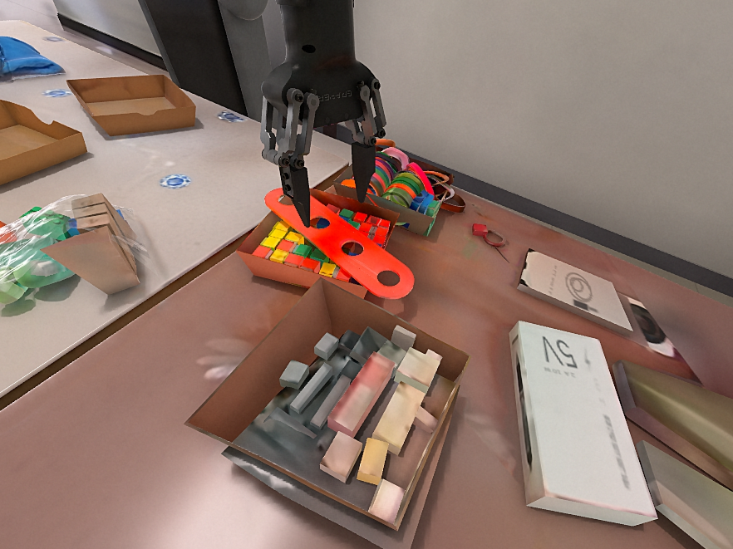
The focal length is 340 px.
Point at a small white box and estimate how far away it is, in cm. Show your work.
Location: (585, 451)
Edge pixels: (573, 333), (592, 518)
Apparent size = √((592 − 573)² + (518 − 333)²) = 186 px
Actual size ≈ 15.3 cm
Distance from the camera = focal length × actual size ÷ apparent size = 340 × 15.3 ÷ 186 = 28.0 cm
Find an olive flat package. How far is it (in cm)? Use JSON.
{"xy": [661, 407], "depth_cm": 30.8}
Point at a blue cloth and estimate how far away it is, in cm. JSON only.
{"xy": [2, 66], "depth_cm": 51.6}
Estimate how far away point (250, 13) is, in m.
0.670
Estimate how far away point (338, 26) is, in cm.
22.4
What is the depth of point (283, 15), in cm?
22.3
